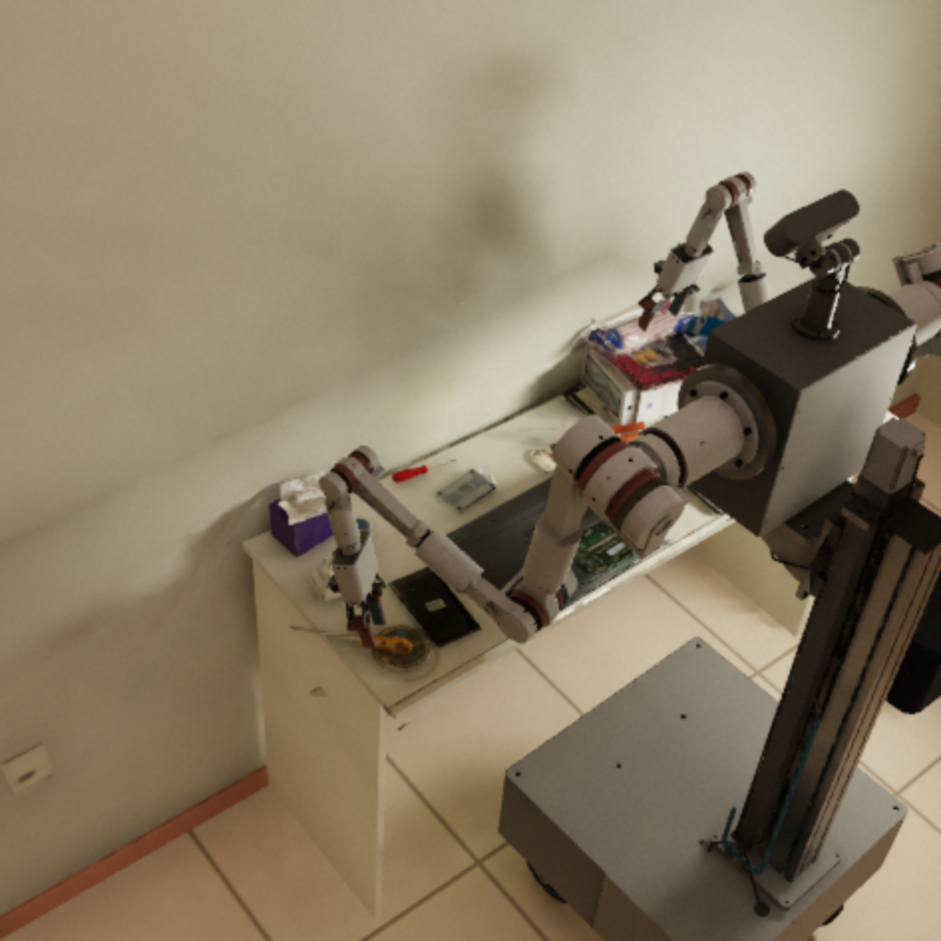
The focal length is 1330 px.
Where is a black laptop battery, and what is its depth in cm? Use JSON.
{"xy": [434, 619], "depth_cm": 229.9}
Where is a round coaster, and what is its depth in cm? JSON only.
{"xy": [400, 631], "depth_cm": 228.5}
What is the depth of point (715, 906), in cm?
236.4
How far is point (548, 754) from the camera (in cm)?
256.9
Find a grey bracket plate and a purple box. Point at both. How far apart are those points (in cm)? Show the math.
Grey bracket plate: at (458, 502), depth ≈ 254.1 cm
Purple box: at (313, 532), depth ≈ 239.6 cm
Offset across the image ≈ 25.6 cm
Depth offset = 254.1 - 239.6 = 14.5 cm
Total distance = √(offset across the image² + depth offset²) = √(25.6² + 14.5²) = 29.4 cm
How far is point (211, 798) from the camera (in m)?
2.805
